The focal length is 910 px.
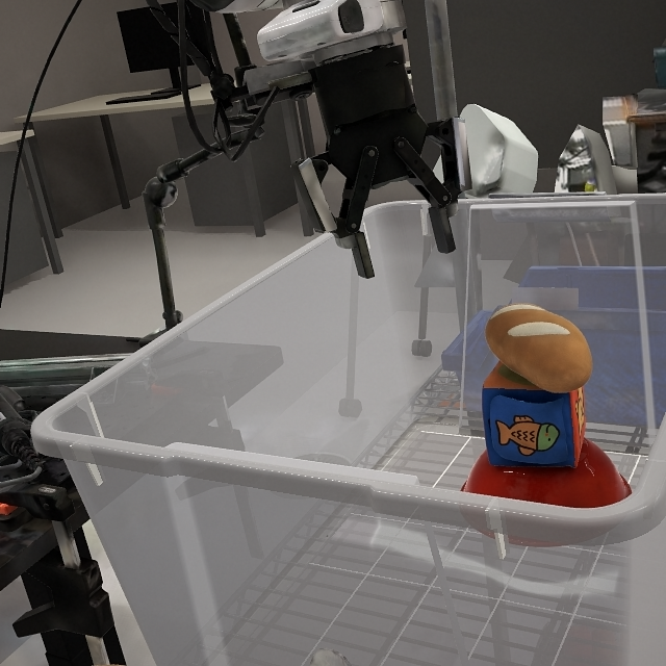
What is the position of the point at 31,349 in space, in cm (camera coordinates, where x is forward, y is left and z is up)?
(138.7, 46.1, -2.5)

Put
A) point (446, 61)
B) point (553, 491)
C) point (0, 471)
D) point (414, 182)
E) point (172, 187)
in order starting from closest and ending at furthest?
point (414, 182) → point (553, 491) → point (0, 471) → point (446, 61) → point (172, 187)

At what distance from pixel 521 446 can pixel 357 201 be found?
26.2 cm

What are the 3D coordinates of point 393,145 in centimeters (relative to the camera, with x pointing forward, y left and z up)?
(70.5, -4.7, 14.6)

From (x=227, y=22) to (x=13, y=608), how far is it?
4.962ft

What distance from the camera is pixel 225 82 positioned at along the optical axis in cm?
75.3

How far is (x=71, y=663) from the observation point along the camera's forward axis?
1.16m

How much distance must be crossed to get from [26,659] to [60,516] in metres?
1.21

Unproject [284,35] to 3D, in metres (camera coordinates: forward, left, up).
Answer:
(0.628, 0.034, 0.206)

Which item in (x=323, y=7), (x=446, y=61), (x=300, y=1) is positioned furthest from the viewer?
(x=446, y=61)

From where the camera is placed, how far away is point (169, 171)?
47.88 inches

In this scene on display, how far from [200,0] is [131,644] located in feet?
4.92

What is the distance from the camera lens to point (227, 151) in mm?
733

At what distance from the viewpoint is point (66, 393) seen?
115.7 centimetres

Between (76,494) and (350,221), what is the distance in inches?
17.27

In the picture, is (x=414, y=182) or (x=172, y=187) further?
(x=172, y=187)

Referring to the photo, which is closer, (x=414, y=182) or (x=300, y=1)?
(x=300, y=1)

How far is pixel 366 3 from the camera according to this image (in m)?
0.65

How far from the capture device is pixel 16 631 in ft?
3.14

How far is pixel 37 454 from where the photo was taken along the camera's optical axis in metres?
1.01

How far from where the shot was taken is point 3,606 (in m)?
2.07

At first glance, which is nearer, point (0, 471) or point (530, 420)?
point (530, 420)

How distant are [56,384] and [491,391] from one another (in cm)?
61.9
